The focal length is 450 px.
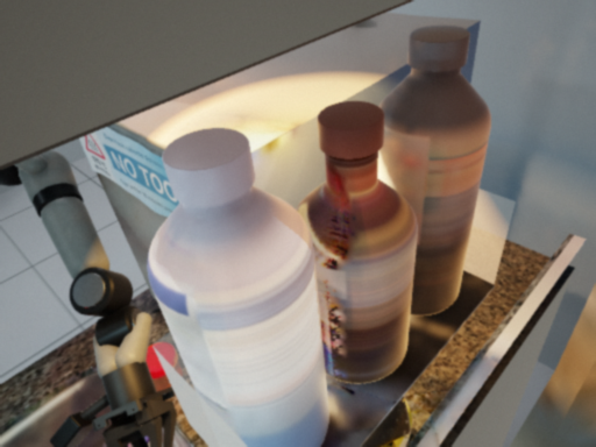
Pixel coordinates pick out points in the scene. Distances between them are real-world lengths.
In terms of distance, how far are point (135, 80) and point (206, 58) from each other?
0.02 meters

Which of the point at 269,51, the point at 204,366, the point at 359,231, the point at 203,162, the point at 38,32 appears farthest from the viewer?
the point at 359,231

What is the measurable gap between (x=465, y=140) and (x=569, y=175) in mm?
1231

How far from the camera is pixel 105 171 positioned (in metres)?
0.63

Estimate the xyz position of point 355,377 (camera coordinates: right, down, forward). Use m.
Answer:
(0.044, 0.118, 0.343)

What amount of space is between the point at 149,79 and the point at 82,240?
58.5cm

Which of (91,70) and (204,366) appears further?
(204,366)

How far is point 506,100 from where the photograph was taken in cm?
133.0

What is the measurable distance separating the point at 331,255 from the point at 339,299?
1.43 inches

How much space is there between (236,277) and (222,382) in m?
0.07

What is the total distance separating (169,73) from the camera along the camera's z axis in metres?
0.10

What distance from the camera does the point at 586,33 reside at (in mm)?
1106

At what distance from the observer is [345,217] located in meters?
0.27

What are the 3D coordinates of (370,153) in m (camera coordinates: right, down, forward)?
(0.041, -0.039, 0.250)

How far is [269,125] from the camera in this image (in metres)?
0.47

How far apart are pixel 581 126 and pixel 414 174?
3.835 feet

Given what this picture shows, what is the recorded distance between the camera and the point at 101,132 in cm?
55.4

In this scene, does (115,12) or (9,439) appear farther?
(9,439)

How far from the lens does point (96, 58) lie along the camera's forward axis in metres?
0.09

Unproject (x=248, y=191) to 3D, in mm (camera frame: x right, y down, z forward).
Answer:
(-23, -15, 203)

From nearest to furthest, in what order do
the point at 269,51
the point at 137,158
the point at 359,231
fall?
1. the point at 269,51
2. the point at 359,231
3. the point at 137,158

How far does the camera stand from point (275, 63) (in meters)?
0.63

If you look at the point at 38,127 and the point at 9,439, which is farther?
the point at 9,439
